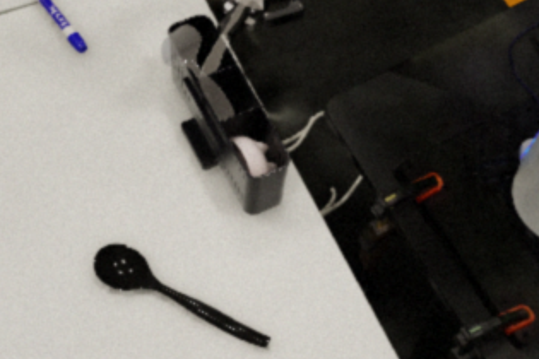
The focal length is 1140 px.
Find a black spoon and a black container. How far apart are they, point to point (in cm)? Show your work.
Black spoon: pixel (117, 272), depth ≈ 144.7 cm
Black container: pixel (207, 153), depth ≈ 154.4 cm
Gap across the image ≈ 17.8 cm
Depth gap = 154.4 - 144.7 = 9.7 cm
Distance = sqrt(gap across the image^2 + depth gap^2) = sqrt(17.8^2 + 9.7^2) = 20.3 cm
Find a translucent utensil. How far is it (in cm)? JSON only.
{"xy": [175, 55], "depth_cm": 147.2}
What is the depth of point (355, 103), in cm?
158.9
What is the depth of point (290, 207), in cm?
153.2
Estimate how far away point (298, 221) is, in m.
1.523
